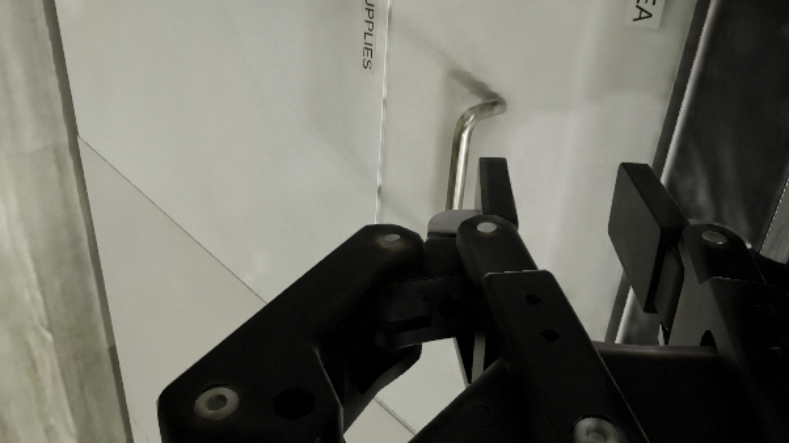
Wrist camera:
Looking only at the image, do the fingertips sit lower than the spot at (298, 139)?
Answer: Yes.
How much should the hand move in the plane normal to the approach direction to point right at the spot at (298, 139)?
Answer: 128mm to the left; 85mm down.
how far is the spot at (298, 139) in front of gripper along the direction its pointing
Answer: About 254mm.
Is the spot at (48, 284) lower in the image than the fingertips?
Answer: Yes.
